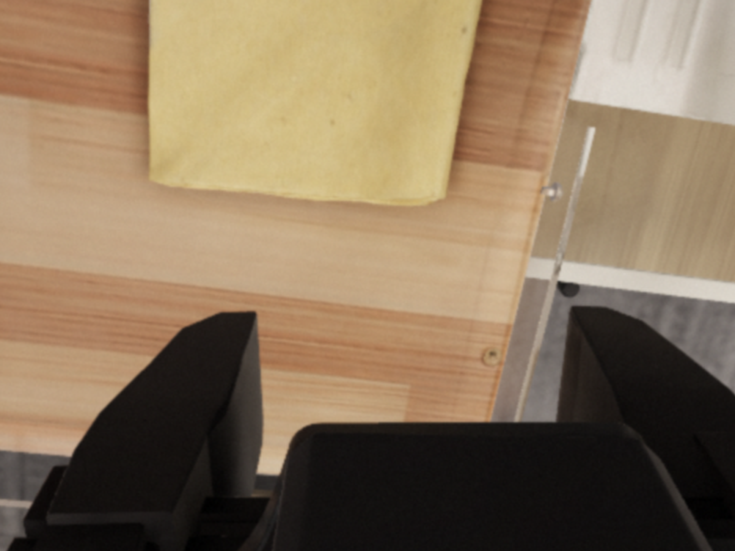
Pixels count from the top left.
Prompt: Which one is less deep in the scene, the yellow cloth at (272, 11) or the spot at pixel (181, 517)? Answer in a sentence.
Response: Of the yellow cloth at (272, 11) and the spot at pixel (181, 517), nearest the camera position is the spot at pixel (181, 517).

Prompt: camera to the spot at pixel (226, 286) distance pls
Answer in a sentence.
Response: The distance between the camera and the spot at pixel (226, 286) comes out to 259 millimeters.

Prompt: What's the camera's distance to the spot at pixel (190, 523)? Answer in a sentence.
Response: The spot at pixel (190, 523) is at a depth of 83 millimeters.

